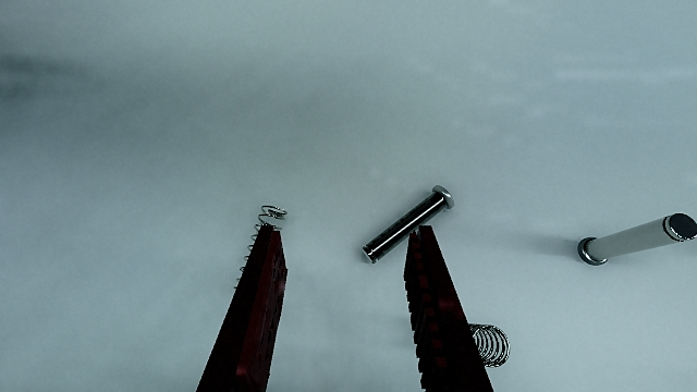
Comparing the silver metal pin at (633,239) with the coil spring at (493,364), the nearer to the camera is the coil spring.
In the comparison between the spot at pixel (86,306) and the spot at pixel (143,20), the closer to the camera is the spot at pixel (86,306).
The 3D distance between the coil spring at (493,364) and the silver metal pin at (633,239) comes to 9.5 cm.
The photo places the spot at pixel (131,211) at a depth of 21.3 cm.
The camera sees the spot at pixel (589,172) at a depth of 21.5 cm.
